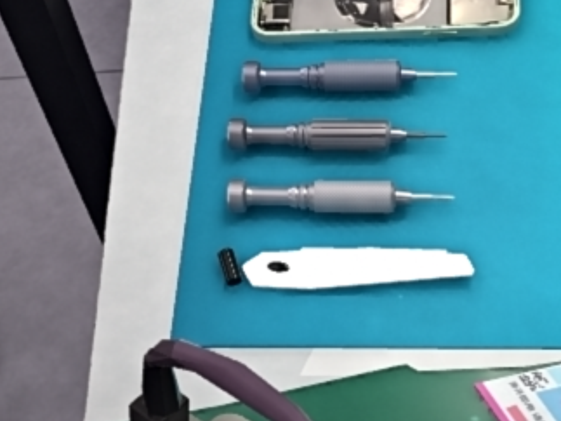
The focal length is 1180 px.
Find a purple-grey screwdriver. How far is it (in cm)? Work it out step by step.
Location: (381, 70)
Edges: (243, 76), (456, 74)
Span in pixels = √((456 − 243)² + (76 − 74)²) = 213 px
Real span ≈ 11.3 cm
Depth = focal length × real span / span in pixels = 1180 × 11.3 / 213 = 62.6 cm
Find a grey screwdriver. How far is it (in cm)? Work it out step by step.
Location: (296, 195)
Edges: (227, 195), (449, 195)
Span in pixels = 449 − 227 = 222 px
Real span ≈ 11.1 cm
Depth = focal length × real span / span in pixels = 1180 × 11.1 / 222 = 59.0 cm
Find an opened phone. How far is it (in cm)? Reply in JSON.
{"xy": [464, 4], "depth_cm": 64.8}
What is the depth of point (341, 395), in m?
0.558
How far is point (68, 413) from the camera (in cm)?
140.8
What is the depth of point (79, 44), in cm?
101.6
